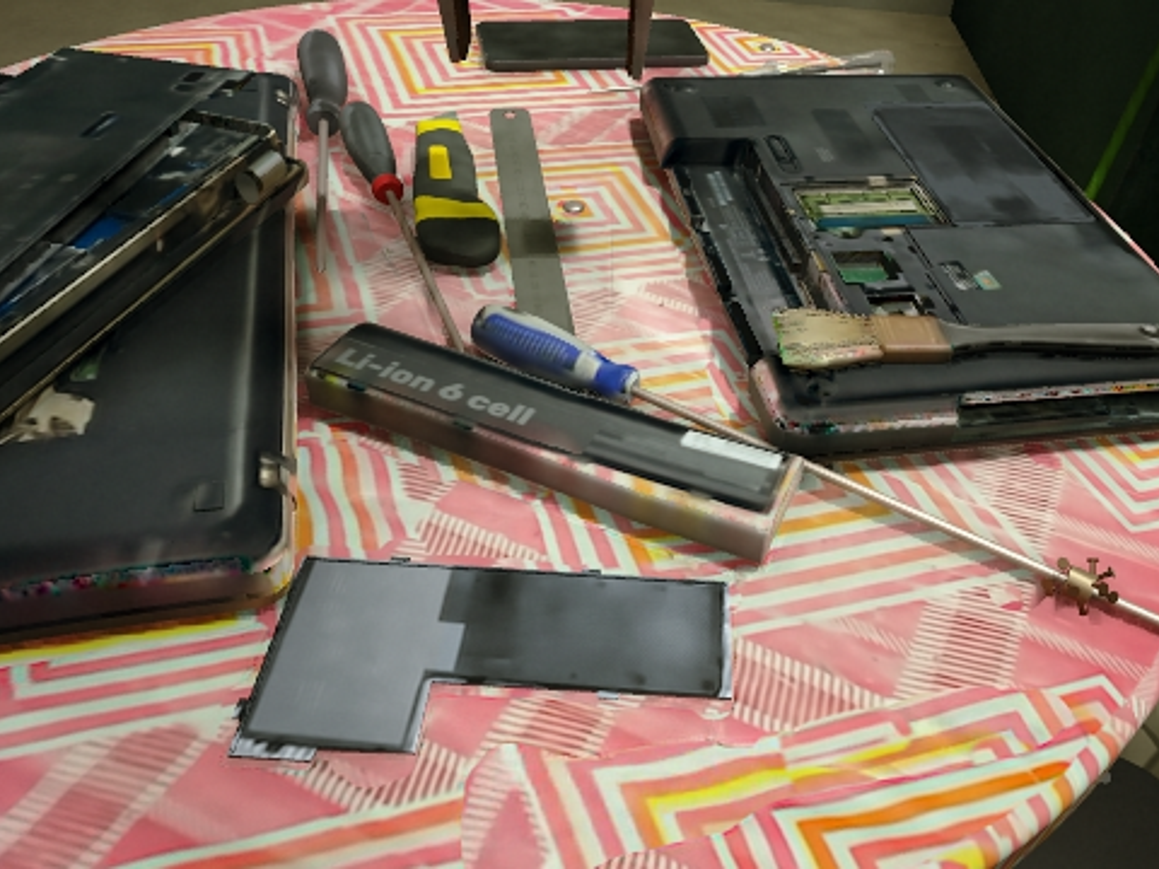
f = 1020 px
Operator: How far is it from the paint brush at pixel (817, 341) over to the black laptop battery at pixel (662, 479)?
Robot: approximately 94 mm
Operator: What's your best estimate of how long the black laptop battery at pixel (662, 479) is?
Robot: approximately 205 mm
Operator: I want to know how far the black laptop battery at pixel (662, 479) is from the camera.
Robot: approximately 387 mm
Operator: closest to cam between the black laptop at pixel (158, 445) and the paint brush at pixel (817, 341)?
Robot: the black laptop
